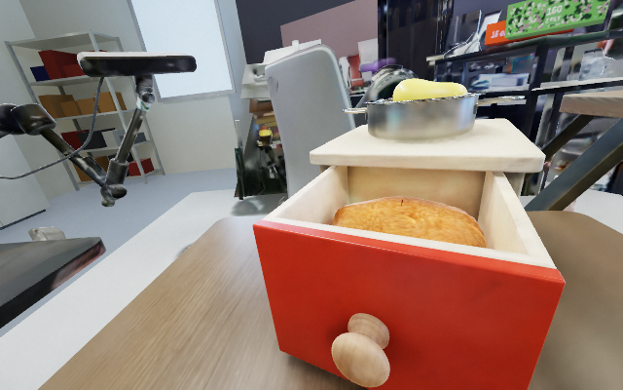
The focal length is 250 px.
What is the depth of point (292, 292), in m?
0.128
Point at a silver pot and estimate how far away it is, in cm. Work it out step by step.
Pixel: (458, 114)
Edges: (432, 98), (436, 139)
Size in the image = sqrt((436 - 432)^2 + (139 - 98)^2) = 41 px
Actual size ≈ 3.0 cm
Distance = focal length * actual size / size in the image = 250 * 3.0 / 41 = 18.3 cm
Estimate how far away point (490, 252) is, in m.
0.086
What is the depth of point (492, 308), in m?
0.084
